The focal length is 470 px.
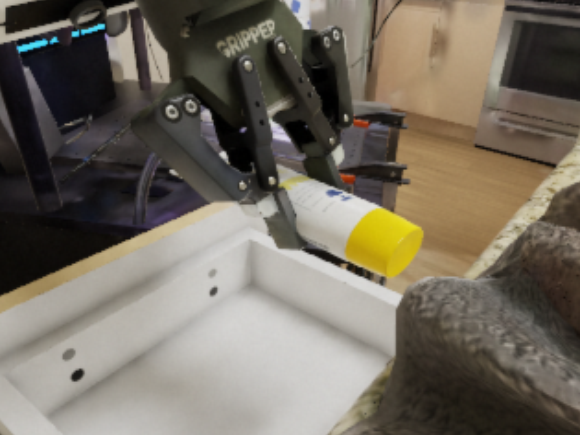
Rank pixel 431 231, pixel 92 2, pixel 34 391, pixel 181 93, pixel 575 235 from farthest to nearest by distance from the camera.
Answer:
pixel 431 231
pixel 34 391
pixel 92 2
pixel 181 93
pixel 575 235

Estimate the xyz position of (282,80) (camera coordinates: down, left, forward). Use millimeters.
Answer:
(-73, 3, 258)

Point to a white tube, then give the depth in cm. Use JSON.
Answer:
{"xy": [313, 209], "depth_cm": 26.0}

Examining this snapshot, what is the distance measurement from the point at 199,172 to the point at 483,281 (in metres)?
0.139

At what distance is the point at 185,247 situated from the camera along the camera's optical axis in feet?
1.319

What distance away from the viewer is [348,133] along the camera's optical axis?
0.811 meters

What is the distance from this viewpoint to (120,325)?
35.4 centimetres

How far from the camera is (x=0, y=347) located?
30.6cm

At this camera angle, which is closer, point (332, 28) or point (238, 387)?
point (332, 28)

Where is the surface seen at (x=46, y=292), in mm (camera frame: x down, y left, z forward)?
(49, 157, 319)

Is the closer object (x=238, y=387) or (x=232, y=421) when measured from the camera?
(x=232, y=421)

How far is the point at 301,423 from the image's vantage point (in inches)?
12.53

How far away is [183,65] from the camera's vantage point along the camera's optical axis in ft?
0.736

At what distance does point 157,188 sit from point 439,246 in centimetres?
147.9

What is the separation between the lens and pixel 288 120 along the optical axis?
27.9 centimetres

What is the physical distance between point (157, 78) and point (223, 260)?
61.98 inches

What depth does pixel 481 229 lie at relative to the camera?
1999mm
